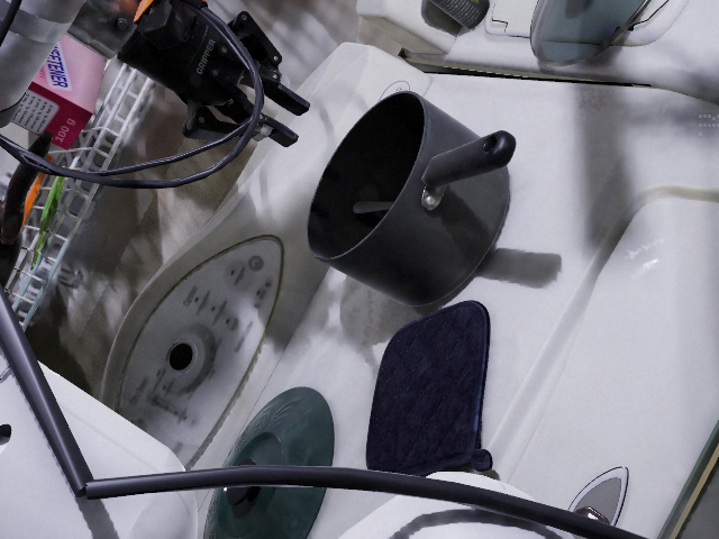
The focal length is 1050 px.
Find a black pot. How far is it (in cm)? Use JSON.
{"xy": [454, 235], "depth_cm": 95.0}
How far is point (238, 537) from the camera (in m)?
1.09
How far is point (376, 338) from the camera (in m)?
1.08
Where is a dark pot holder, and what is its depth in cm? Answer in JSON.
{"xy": [408, 436], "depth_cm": 93.6}
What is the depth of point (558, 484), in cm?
82.0
